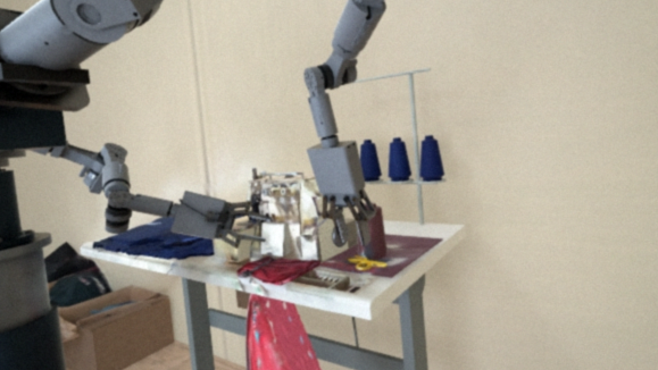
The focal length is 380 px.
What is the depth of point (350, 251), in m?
0.978
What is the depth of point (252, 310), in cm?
84.0
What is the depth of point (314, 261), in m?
0.887
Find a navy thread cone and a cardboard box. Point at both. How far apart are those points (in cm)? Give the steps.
Navy thread cone: pixel (397, 149), depth ≈ 117.5 cm
Cardboard box: pixel (96, 360), depth ≈ 181.5 cm
Offset in the image plane ≈ 173.2 cm
Depth offset = 181.5 - 117.5 = 64.0 cm
Total distance = √(offset in the image plane² + depth offset²) = √(173.2² + 64.0²) = 184.6 cm
